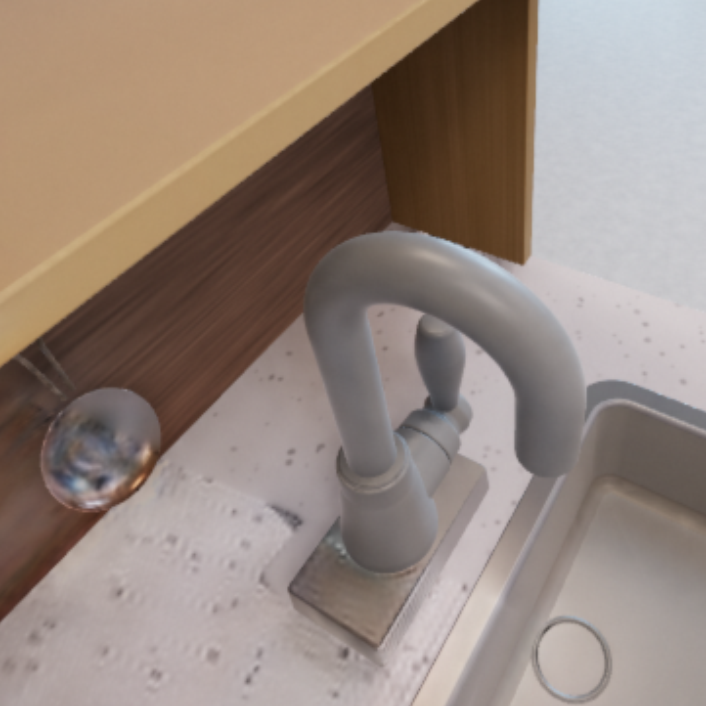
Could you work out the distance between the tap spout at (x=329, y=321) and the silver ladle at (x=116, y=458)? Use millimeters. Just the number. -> 179
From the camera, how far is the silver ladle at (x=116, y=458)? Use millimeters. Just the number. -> 331
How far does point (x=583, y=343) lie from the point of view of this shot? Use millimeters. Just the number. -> 375
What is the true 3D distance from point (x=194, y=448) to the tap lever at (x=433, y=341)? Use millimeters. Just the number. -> 168
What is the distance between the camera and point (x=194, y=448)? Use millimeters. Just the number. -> 378
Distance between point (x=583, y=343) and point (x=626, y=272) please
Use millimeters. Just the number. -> 942
